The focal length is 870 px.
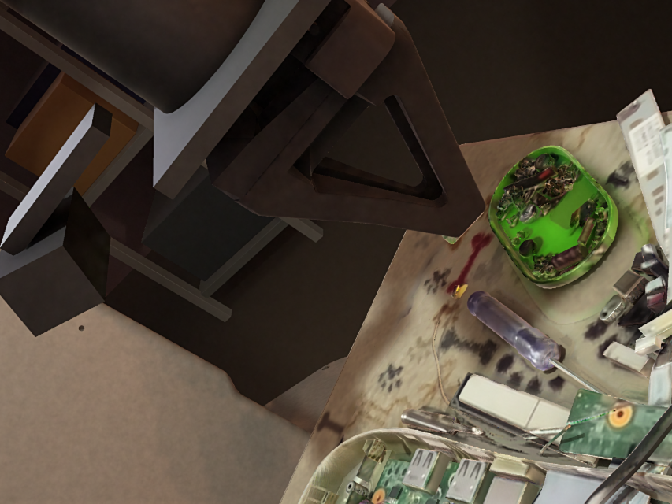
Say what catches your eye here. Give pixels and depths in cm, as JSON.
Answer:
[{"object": "shiny metal cylinder", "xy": [416, 417], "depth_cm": 33.3}, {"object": "long white block", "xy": [526, 414], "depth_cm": 28.5}, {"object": "long flat strip", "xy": [644, 117], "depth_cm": 31.8}, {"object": "screwdriver", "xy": [538, 347], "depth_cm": 29.5}]

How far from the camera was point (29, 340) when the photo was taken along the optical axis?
60.8 centimetres

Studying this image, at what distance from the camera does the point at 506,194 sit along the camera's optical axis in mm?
365

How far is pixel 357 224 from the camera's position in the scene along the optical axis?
217.3 cm

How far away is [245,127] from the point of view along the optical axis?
0.815ft

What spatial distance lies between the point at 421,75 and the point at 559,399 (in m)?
0.119

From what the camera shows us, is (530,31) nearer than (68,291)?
No

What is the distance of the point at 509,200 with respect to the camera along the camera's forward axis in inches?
14.26

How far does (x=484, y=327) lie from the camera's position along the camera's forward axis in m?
0.339

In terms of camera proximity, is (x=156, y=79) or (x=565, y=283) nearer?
(x=156, y=79)

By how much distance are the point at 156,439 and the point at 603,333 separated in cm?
44.0

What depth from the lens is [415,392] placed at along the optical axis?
0.352 metres

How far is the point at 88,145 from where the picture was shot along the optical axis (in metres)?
0.248

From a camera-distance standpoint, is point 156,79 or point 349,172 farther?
point 349,172

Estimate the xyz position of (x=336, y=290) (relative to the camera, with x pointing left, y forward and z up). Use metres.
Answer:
(0.000, 2.073, -0.093)

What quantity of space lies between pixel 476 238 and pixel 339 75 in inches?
6.87

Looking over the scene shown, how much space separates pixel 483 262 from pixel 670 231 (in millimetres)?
97

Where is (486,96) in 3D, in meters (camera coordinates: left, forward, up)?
(-0.346, 2.003, 0.358)
